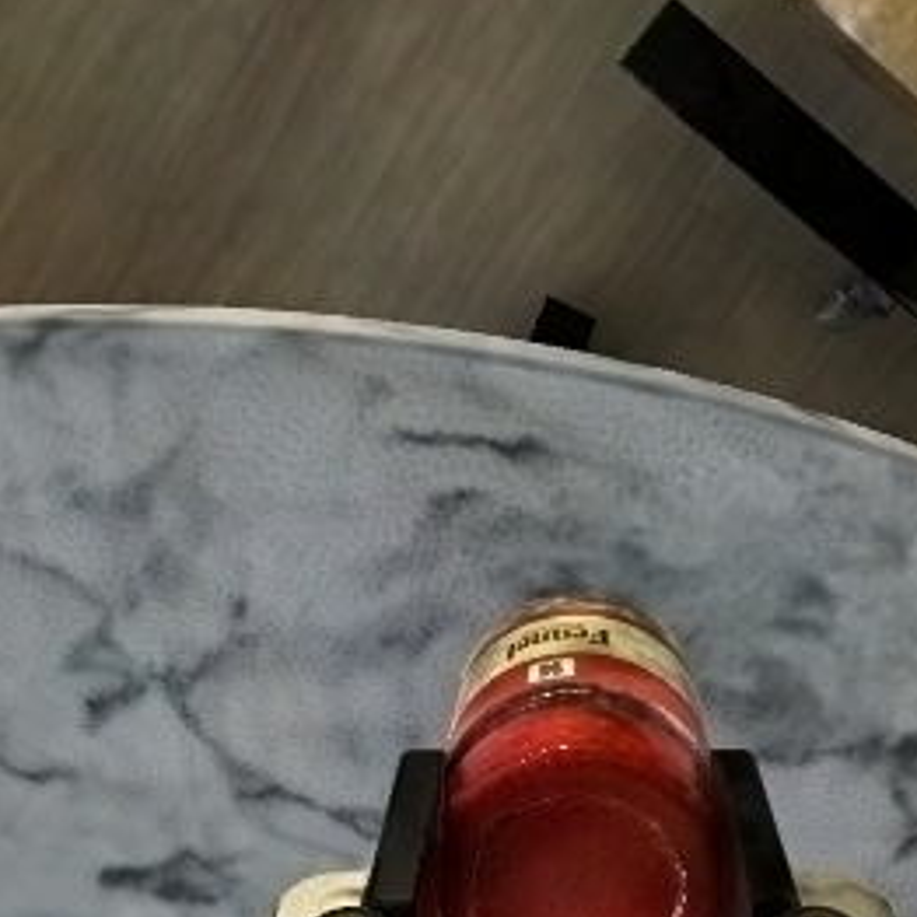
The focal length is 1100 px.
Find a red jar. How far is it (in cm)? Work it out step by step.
Location: (628, 652)
Endpoints: (459, 690), (699, 693)
Size in the image = sqrt((699 - 459)**2 + (693 - 690)**2) = 240 px
Real size ~ 4.1 cm
Depth = focal length * real size / size in the image = 1100 * 4.1 / 240 = 18.8 cm
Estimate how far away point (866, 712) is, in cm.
25.3
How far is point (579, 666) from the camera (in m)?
0.176
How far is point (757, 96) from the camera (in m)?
0.821
